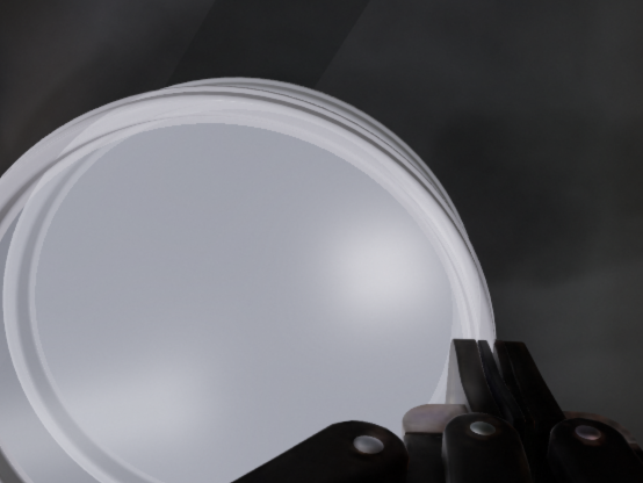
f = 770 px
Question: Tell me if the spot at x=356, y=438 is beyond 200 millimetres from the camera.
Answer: No.

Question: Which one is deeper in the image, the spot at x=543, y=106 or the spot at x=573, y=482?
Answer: It's the spot at x=543, y=106.

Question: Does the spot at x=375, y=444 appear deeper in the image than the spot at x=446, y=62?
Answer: No.

